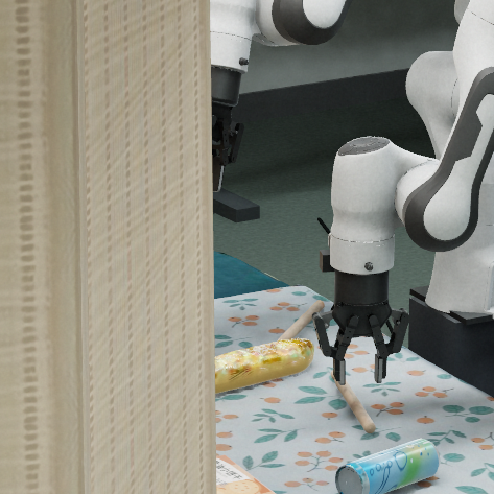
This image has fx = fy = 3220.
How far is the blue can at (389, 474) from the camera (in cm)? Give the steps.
Actual size ~ 5.3 cm
Opposite edges: (381, 451), (394, 489)
Size in the image = sqrt((394 - 381)**2 + (489 - 451)**2) = 40 px
Distance from the camera = focal length * actual size / size in the image = 3220 * 5.3 / 40 = 426.6 cm
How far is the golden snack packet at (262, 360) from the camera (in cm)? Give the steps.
Actual size ~ 5.5 cm
Opposite edges: (259, 345), (267, 381)
Size in the image = sqrt((267 - 259)**2 + (381 - 345)**2) = 37 px
Distance from the camera = focal length * actual size / size in the image = 3220 * 5.5 / 37 = 478.6 cm
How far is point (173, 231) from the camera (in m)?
3.485
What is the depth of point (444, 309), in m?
4.957
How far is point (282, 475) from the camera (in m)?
4.299
